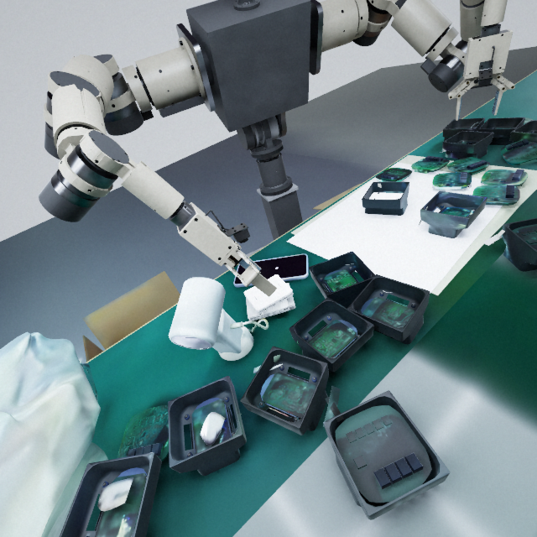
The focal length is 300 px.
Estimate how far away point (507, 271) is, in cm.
50.3
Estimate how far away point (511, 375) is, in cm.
37.6
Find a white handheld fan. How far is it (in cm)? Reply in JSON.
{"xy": [189, 328], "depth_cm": 37.2}
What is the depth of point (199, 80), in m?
0.79
